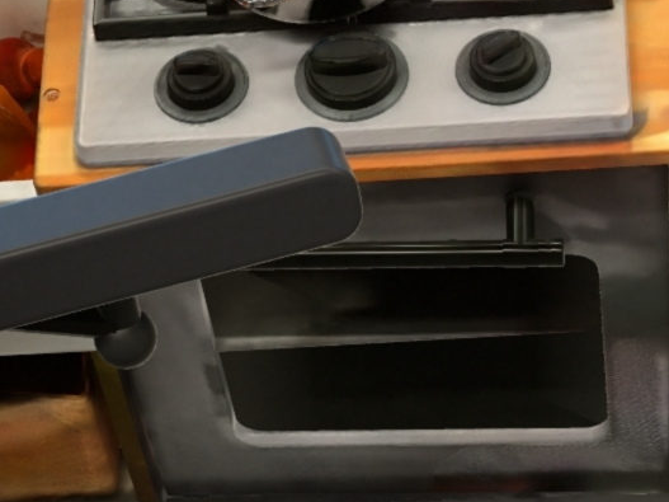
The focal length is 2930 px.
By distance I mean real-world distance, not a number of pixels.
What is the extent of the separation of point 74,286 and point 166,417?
0.810 metres

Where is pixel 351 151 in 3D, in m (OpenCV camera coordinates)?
(0.009, -0.052, 1.536)

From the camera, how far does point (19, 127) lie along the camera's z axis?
159.0 centimetres

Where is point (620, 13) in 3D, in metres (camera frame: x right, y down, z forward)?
(0.151, -0.125, 1.550)

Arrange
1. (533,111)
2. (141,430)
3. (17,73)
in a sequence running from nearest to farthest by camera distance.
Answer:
(533,111) < (17,73) < (141,430)

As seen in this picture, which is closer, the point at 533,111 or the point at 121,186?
the point at 121,186

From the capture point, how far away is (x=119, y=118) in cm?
154.6

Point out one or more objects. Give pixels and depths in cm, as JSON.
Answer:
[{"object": "stove knob", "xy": [345, 84], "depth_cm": 152.6}]

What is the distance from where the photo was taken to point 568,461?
5.893 feet

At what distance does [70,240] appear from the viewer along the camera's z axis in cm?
96.7

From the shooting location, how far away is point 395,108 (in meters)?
1.529

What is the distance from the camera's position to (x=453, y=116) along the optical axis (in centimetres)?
152.2

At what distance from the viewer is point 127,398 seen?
1749mm

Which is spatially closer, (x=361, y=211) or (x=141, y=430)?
(x=361, y=211)

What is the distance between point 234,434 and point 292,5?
366mm

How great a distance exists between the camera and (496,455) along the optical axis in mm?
1795

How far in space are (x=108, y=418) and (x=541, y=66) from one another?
1.409 ft

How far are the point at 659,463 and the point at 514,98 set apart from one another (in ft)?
1.170
